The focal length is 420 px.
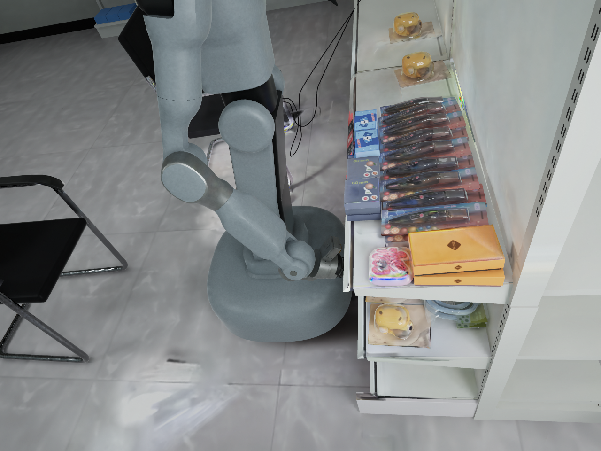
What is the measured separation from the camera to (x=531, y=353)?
3.374 ft

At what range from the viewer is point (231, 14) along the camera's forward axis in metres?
0.89

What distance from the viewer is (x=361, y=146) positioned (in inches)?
41.88

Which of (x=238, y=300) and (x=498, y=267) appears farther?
(x=238, y=300)

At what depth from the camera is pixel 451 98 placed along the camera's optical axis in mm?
1253

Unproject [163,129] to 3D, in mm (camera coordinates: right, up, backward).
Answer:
(-284, 199, -881)

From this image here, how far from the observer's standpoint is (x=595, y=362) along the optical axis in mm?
1266

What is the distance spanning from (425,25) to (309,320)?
117.6cm

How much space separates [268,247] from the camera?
1.00 m

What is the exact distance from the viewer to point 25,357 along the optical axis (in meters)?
1.84

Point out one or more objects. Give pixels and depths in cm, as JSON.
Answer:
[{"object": "yellow toy pack", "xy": [415, 62], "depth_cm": 131.8}, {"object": "orange box", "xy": [466, 276], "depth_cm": 79.7}, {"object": "grey box", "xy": [370, 169], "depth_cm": 102.2}, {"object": "tool pack", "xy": [444, 197], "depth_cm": 91.7}]

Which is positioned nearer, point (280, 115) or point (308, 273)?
point (308, 273)

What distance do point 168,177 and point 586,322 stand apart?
1053mm

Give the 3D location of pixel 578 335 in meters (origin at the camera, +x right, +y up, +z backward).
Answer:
(0.678, -0.269, -1.034)

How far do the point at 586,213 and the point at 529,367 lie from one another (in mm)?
592

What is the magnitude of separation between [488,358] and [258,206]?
26.43 inches

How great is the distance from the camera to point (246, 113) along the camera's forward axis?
1.03 m

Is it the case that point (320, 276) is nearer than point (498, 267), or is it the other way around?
point (498, 267)
